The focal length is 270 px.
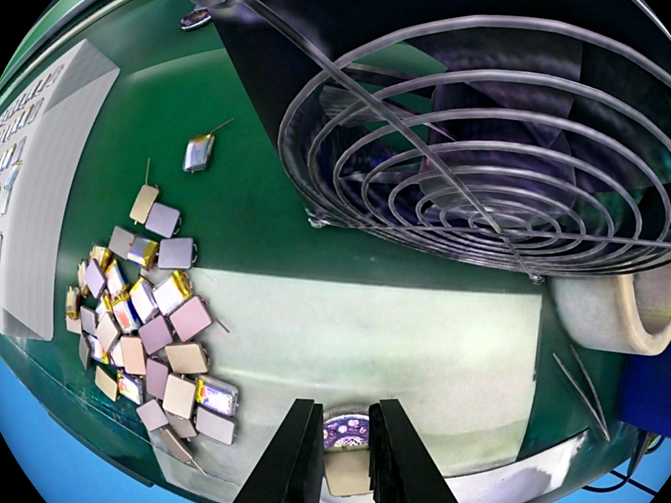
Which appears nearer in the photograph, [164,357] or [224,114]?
[164,357]

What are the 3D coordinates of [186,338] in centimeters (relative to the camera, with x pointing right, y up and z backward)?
(-7.9, -4.5, -12.2)

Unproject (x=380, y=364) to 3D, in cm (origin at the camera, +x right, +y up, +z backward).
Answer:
(2.1, -5.4, -12.0)

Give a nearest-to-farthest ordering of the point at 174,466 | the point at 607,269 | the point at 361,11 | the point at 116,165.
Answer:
the point at 361,11
the point at 607,269
the point at 174,466
the point at 116,165

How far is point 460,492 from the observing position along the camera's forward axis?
0.100 meters

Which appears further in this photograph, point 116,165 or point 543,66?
point 116,165

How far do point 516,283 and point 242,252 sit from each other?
0.484 ft

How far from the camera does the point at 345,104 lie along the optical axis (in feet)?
0.202

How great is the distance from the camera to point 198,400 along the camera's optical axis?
11.7cm

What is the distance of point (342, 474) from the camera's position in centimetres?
7.2

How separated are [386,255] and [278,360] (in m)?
0.075

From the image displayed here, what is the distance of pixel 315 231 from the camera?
0.436ft

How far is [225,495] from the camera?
0.359 ft

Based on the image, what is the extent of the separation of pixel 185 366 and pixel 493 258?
156 mm

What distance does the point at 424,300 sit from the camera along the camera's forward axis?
4.88 inches

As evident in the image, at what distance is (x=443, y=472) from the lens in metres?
0.107

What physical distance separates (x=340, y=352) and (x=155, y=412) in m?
0.121
